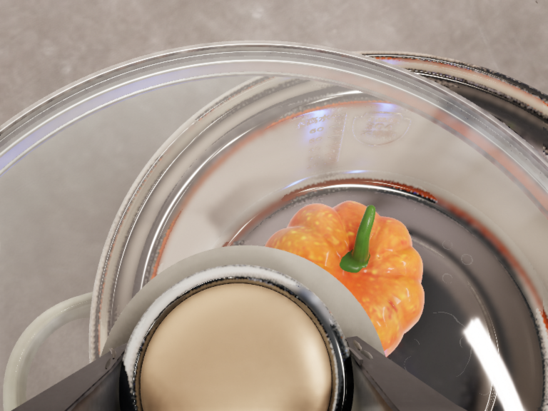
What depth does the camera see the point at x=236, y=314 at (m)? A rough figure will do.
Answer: The camera is 0.11 m from the point at x=236, y=314.
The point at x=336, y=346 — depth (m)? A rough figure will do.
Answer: Looks like 0.11 m.
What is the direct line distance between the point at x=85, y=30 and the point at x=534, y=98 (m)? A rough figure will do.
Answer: Roughly 0.34 m in a straight line.
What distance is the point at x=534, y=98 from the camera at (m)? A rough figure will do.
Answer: Somewhere near 0.25 m.
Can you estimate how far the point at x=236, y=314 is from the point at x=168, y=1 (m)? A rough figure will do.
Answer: Close to 0.40 m.
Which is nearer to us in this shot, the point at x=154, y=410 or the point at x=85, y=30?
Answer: The point at x=154, y=410 is closer to the camera.
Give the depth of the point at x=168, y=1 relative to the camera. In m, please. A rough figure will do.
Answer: The camera is 0.45 m from the point at x=168, y=1.
